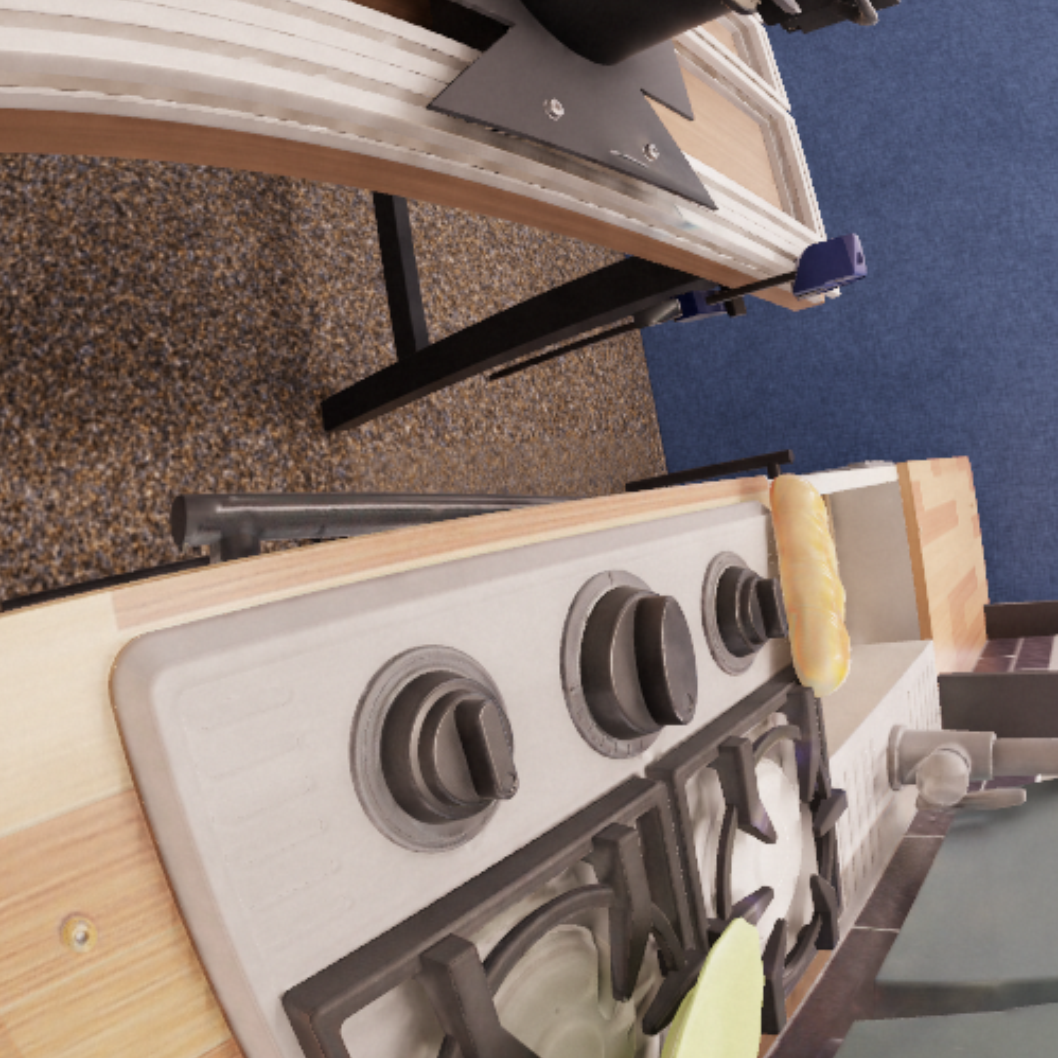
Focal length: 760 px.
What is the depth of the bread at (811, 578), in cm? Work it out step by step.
Actual span ≈ 9.9 cm
Edges: (795, 475), (829, 692)
Span in the image = √((829 − 795)² + (692 − 475)²) = 220 px
Distance = focal length × actual span ÷ span in the image = 760 × 9.9 ÷ 220 = 34.2 cm
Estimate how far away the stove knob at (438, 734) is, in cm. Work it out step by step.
Actual span ≈ 3.4 cm
Edges: (412, 678), (476, 813)
Span in the image = √((476 − 412)² + (813 − 678)²) = 149 px
Distance = focal length × actual span ÷ span in the image = 760 × 3.4 ÷ 149 = 17.3 cm
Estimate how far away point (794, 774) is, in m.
0.344
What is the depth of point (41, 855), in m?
0.107
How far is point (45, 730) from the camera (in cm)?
11.1
